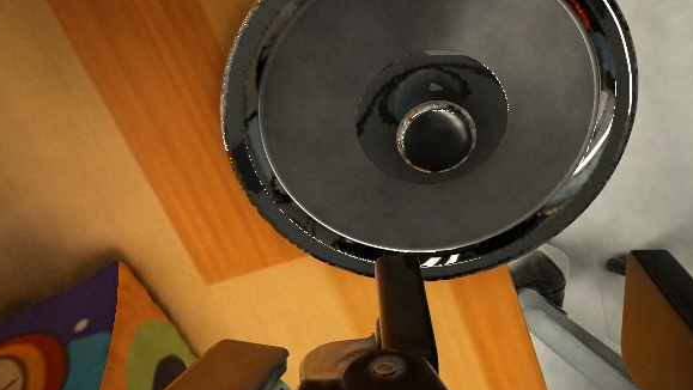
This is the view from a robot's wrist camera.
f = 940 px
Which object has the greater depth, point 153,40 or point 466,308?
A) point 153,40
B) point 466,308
B

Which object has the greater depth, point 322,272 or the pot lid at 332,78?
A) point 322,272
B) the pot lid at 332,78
A

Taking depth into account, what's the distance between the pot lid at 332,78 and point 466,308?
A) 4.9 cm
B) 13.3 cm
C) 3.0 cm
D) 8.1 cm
D

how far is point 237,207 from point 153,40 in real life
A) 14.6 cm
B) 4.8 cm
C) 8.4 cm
B

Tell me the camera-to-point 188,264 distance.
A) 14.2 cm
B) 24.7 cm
B

